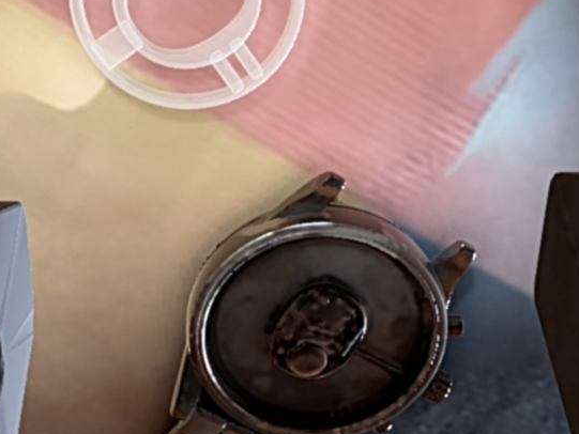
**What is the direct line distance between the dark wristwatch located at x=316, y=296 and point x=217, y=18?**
0.049 metres

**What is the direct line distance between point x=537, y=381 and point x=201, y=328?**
0.066 metres

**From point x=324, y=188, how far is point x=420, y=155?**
0.020 metres

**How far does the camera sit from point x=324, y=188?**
0.160 metres

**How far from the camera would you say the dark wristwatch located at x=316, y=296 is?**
0.168 metres

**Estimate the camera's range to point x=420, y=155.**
0.169 metres

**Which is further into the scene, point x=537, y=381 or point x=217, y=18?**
point x=537, y=381

